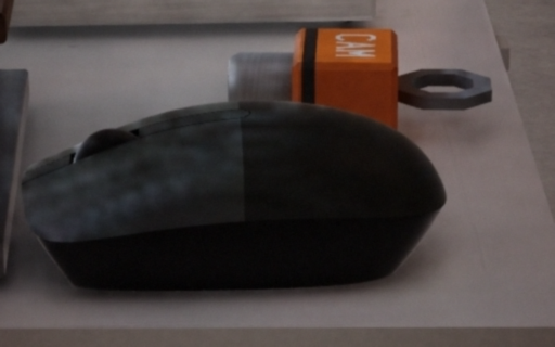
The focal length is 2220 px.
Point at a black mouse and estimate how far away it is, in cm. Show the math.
Pixel: (364, 182)
Opposite edges: (21, 200), (445, 190)
Size in the image = √((445 - 21)² + (200 - 190)²) = 424 px
Real size ≈ 11.0 cm
Distance = focal length × real size / size in the image = 2220 × 11.0 / 424 = 57.6 cm
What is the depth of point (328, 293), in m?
0.572
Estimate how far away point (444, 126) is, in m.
0.699
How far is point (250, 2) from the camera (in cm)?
79.4
